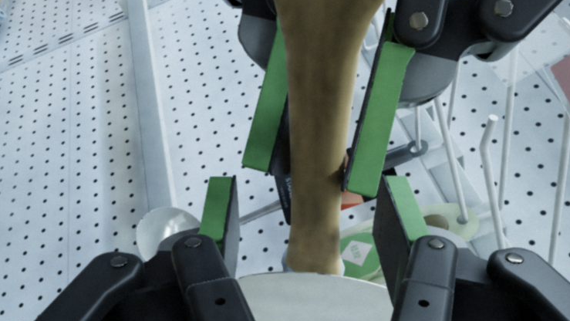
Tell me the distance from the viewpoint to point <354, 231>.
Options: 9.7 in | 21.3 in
21.3 in
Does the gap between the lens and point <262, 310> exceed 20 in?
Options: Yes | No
No
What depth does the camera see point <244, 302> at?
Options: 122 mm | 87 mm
122 mm
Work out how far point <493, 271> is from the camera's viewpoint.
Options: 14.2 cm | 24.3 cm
14.2 cm
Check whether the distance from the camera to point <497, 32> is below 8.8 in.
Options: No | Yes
Yes
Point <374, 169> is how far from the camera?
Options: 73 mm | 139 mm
139 mm
